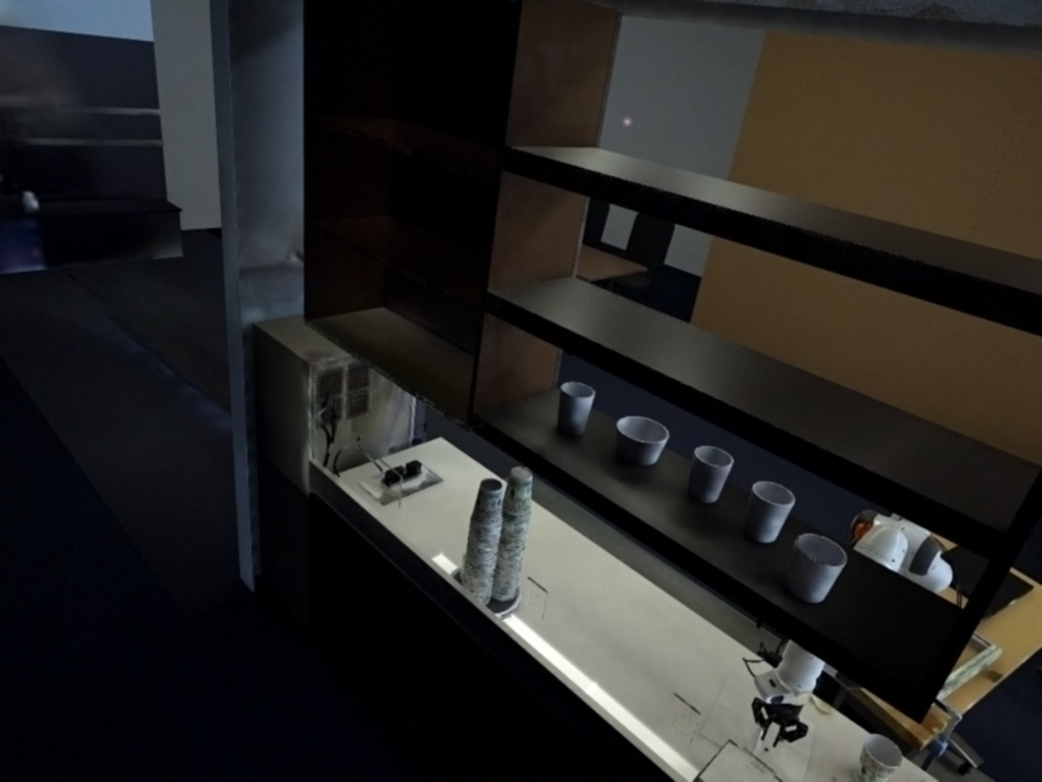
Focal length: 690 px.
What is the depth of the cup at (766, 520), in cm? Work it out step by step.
Actual span ≈ 12.2 cm
Edge pixels: (761, 541), (776, 483)
Span in the image = √((776 − 761)² + (541 − 483)²) = 60 px
Distance from the camera = focal length × actual span / span in the image = 690 × 12.2 / 60 = 140.3 cm
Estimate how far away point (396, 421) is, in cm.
272.5
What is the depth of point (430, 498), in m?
2.496
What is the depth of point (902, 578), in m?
1.366
